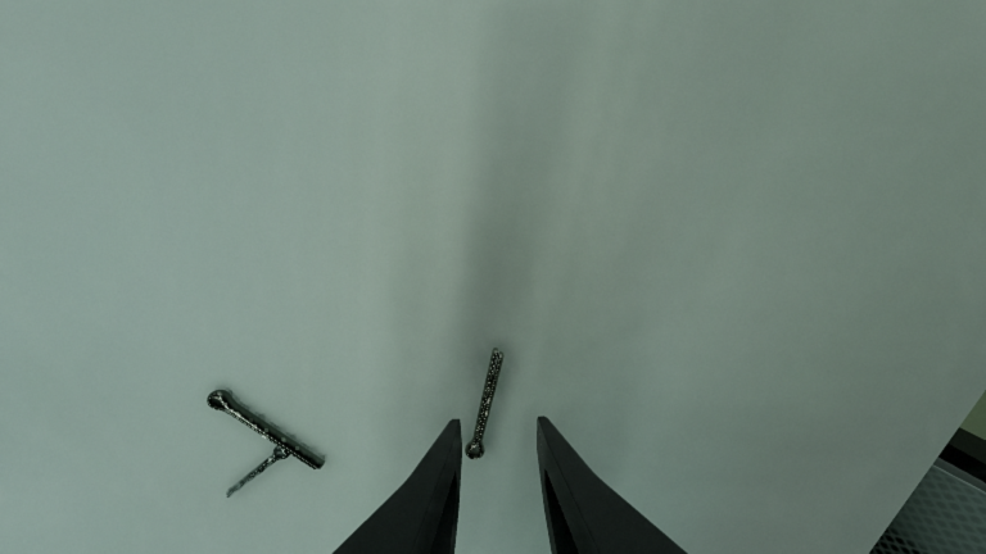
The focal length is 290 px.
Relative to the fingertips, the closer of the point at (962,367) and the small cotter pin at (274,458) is the small cotter pin at (274,458).
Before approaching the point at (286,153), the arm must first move 6.9 centimeters left and 9.1 centimeters up.
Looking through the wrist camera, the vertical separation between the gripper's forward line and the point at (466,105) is 10.4 centimeters up.
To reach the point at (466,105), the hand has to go left.
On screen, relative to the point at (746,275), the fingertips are lower.
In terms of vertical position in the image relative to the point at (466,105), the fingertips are further down.
